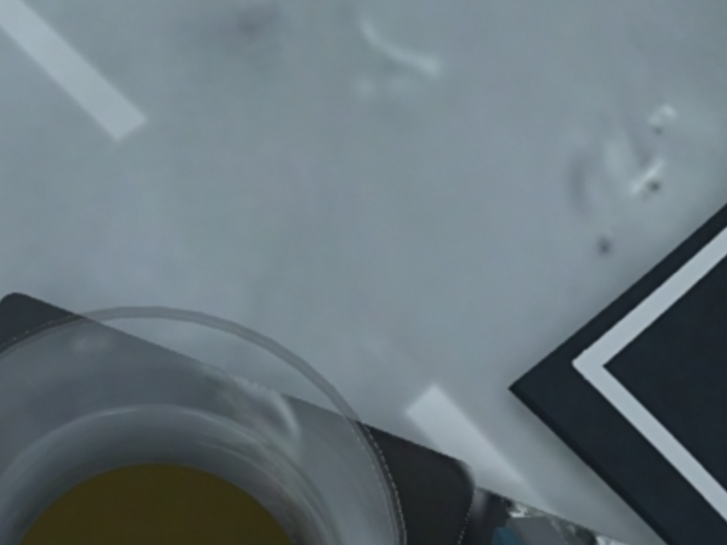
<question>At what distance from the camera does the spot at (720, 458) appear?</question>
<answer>Relative to the camera, the spot at (720, 458) sits at a depth of 25.8 centimetres.</answer>
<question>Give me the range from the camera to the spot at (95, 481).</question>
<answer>Judging by eye, the spot at (95, 481) is 18.8 centimetres from the camera.</answer>
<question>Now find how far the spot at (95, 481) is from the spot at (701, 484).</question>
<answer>Straight-line distance, the spot at (701, 484) to the spot at (95, 481): 17.1 centimetres.</answer>
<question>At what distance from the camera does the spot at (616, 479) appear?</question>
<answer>The estimated depth of the spot at (616, 479) from the camera is 24.8 centimetres.</answer>
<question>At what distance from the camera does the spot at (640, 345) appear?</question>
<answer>The depth of the spot at (640, 345) is 26.8 centimetres.</answer>
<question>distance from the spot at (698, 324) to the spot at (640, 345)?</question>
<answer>Between the spot at (698, 324) and the spot at (640, 345), the distance is 2.4 centimetres.</answer>
